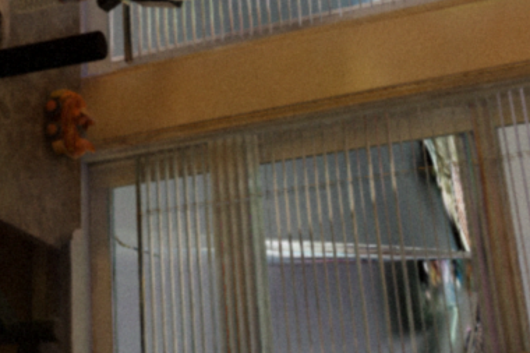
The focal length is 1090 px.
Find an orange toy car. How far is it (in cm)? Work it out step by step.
Position in the image: (70, 133)
Opposite edges: (69, 89), (69, 160)
Size in the image = 160 - 89 = 71 px
Real size ~ 12.3 cm
Depth = focal length * real size / size in the image = 1090 * 12.3 / 71 = 188.8 cm
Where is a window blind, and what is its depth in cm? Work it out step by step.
Position in the image: (250, 304)
Opposite edges: (207, 265), (266, 258)
Size in the image = sqrt((266 - 207)**2 + (265 - 258)**2) = 59 px
Real size ~ 10.7 cm
Depth = focal length * real size / size in the image = 1090 * 10.7 / 59 = 197.7 cm
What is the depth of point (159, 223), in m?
2.012
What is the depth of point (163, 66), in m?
2.095
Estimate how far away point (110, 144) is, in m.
2.096
